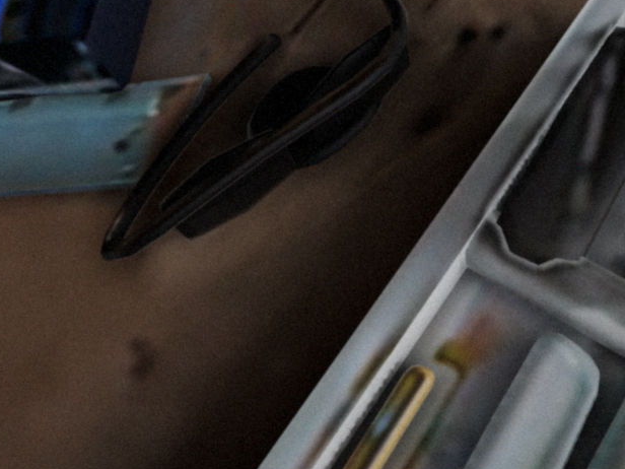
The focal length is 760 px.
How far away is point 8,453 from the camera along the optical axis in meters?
0.28

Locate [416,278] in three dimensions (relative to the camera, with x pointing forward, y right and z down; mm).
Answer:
(235, 32, 14)

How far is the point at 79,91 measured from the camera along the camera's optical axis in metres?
0.34

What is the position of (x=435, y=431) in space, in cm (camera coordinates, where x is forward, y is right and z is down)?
(22.9, 3.8, 6.0)

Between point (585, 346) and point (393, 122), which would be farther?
point (393, 122)

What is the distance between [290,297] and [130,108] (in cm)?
11.5

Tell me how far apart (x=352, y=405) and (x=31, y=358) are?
5.49 inches

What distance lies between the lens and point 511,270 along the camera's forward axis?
0.23 metres

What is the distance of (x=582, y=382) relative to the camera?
0.21m

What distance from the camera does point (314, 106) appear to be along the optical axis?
262mm

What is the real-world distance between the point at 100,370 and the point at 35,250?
0.06 metres

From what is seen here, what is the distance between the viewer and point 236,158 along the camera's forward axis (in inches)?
10.26

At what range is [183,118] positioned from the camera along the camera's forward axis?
32.4 cm

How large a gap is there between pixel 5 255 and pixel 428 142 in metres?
0.18

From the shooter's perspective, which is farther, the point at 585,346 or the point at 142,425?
the point at 142,425

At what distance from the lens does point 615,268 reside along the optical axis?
0.24 metres
